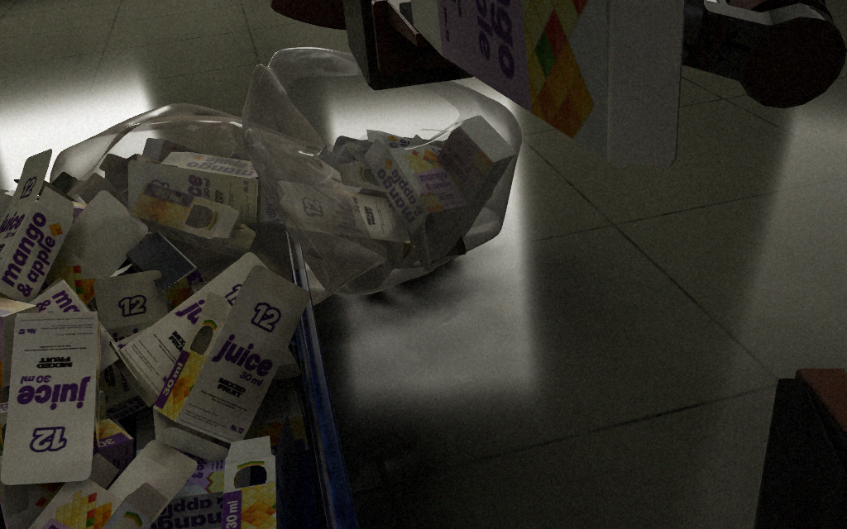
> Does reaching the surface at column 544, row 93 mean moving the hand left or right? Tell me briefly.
Should be right.
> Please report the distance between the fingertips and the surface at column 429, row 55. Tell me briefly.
The gap is 10.9 inches.
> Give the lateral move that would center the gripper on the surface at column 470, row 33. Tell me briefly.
My estimate is 0.6 inches right.
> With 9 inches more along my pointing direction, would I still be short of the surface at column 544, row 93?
nope
